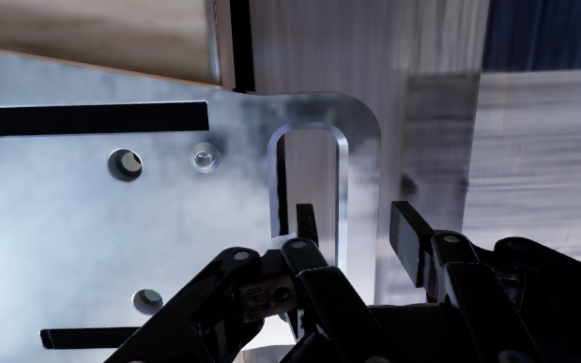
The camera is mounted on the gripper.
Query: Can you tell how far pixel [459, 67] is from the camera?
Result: Around 86.8 cm.
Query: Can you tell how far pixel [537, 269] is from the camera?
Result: Around 10.5 cm.
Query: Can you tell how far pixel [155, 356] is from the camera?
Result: Around 7.5 cm.
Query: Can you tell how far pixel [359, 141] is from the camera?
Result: Around 15.6 cm.
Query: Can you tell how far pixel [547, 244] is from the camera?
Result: Around 100.6 cm.
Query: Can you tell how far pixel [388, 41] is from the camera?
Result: Around 85.2 cm.
